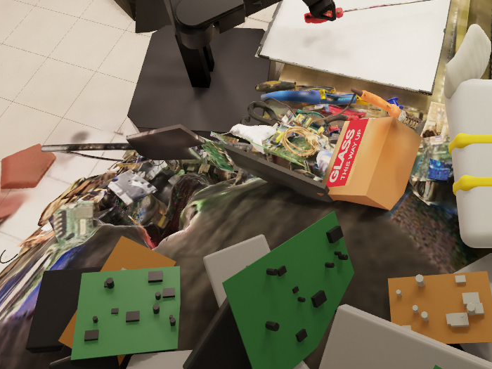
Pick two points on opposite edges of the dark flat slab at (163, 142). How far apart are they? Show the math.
Real span ≈ 18.7 cm
Edge pixels: (129, 143), (205, 141)
Apparent span = √((205 - 129)² + (143 - 141)²) = 76 px
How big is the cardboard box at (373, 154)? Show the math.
Real span ≈ 17.9 cm
Edge pixels: (357, 202), (386, 117)
Apparent span = √((386 - 357)² + (202 - 117)²) = 90 px
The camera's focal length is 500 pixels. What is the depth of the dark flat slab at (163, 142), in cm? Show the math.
Depth = focal length · real span / apparent span = 500 · 18.7 / 76 = 123.0 cm
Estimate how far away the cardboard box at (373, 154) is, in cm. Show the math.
Depth = focal length · real span / apparent span = 500 · 17.9 / 90 = 99.4 cm
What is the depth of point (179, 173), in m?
1.591
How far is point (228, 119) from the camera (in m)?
2.190
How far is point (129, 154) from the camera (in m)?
1.497
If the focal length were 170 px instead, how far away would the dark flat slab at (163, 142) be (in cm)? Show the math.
Depth = focal length · real span / apparent span = 170 · 18.7 / 76 = 41.8 cm
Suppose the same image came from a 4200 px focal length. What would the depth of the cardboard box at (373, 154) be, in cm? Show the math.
Depth = focal length · real span / apparent span = 4200 · 17.9 / 90 = 835.3 cm
